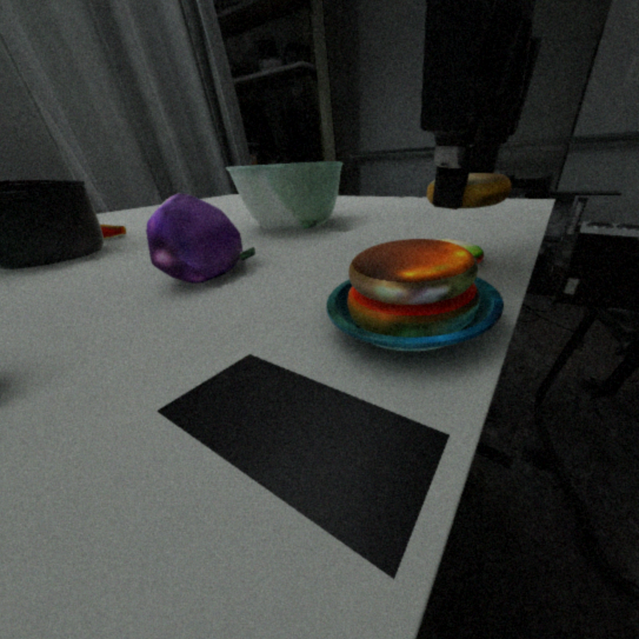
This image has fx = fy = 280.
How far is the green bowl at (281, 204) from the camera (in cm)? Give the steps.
Real size ~ 13.2 cm
Opposite edges: (242, 199), (337, 194)
Apparent size = sqrt((337 - 242)**2 + (199 - 194)**2) = 95 px
Distance = focal length * real size / apparent size = 280 * 13.2 / 95 = 38.9 cm
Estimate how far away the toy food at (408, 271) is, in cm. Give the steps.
Real size ~ 6.2 cm
Opposite edges: (348, 271), (477, 271)
Apparent size = 477 - 348 = 129 px
Distance = focal length * real size / apparent size = 280 * 6.2 / 129 = 13.5 cm
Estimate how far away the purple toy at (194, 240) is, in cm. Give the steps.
Real size ~ 7.3 cm
Opposite edges: (160, 270), (225, 214)
Apparent size = sqrt((225 - 160)**2 + (270 - 214)**2) = 86 px
Distance = focal length * real size / apparent size = 280 * 7.3 / 86 = 23.8 cm
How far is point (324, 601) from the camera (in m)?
0.064
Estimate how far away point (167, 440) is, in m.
0.105
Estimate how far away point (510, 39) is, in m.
0.157
